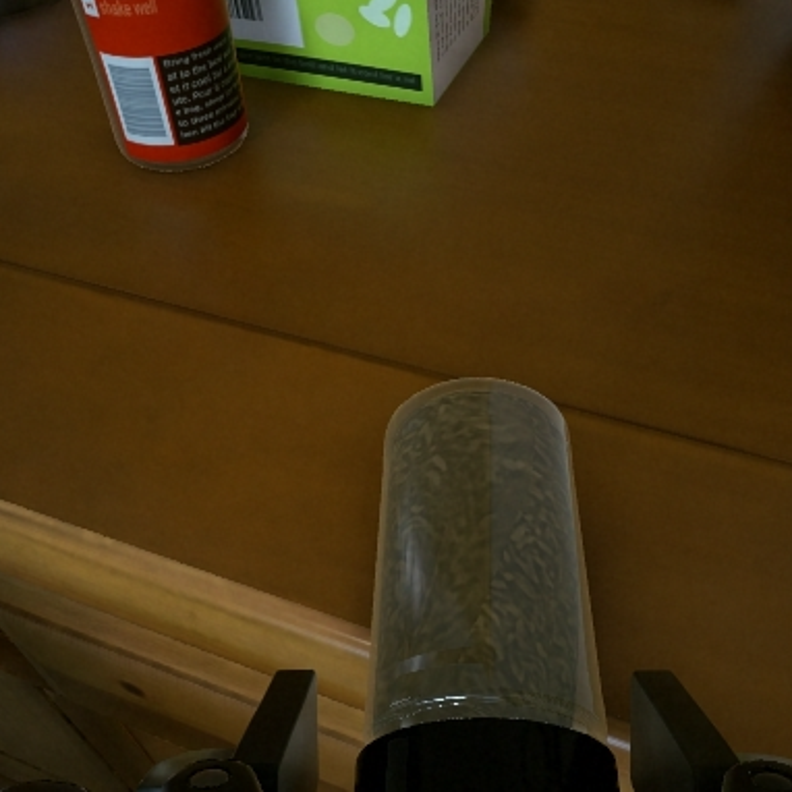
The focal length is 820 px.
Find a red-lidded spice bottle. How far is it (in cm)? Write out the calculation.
Position in the image: (166, 100)
Edges: (100, 88), (237, 64)
Span in the image = √((237 - 100)² + (88 - 64)²) = 139 px
True span ≈ 5.1 cm
Distance from the camera = focal length · true span / span in the image = 820 · 5.1 / 139 = 30.1 cm
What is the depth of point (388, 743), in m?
0.130
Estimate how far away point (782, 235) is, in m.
0.282
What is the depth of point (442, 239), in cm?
28.5
